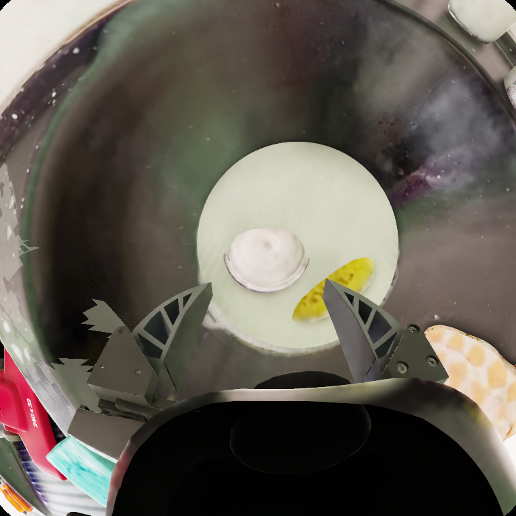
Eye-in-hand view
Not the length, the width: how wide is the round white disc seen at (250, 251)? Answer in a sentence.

The real-world width of the round white disc seen at (250, 251) is close to 88 millimetres.

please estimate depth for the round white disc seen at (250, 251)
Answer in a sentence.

Looking through the camera, the round white disc seen at (250, 251) is about 277 millimetres away.

